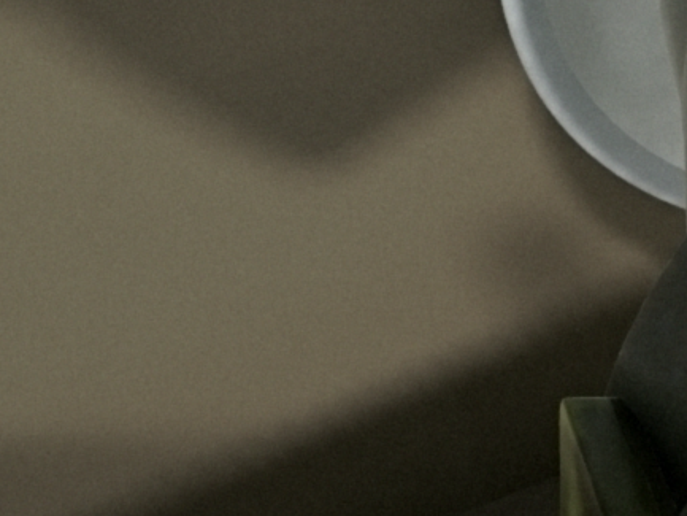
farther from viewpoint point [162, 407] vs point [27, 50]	point [162, 407]
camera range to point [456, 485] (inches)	17.5
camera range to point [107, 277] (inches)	13.5
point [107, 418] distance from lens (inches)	15.3
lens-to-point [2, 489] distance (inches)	16.0
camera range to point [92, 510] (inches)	16.6
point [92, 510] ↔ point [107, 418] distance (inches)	1.8
